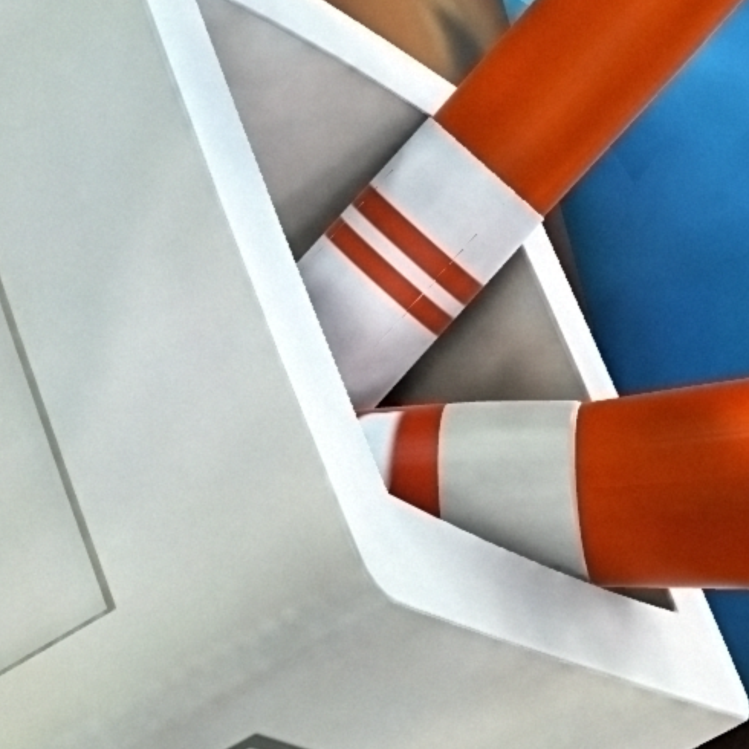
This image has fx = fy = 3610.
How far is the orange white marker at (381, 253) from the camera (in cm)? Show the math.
True size ≈ 1.4 cm
Edges: (339, 215), (453, 318)
Size in the image = sqrt((453 - 339)^2 + (318 - 215)^2) = 154 px
Depth = focal length * true size / size in the image = 3610 * 1.4 / 154 = 32.8 cm
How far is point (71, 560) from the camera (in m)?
0.276
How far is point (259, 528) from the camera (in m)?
0.266
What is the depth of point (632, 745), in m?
0.307
